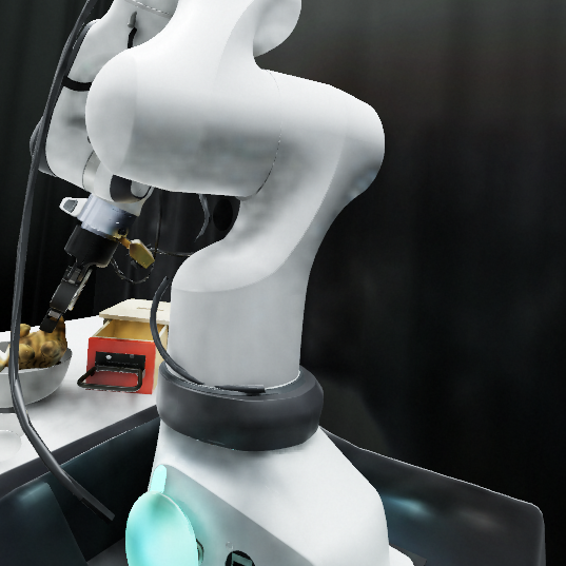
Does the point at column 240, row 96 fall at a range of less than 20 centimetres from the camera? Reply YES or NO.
NO.
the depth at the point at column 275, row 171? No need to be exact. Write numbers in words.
Thirty-six centimetres.
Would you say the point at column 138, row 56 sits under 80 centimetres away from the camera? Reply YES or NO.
YES.
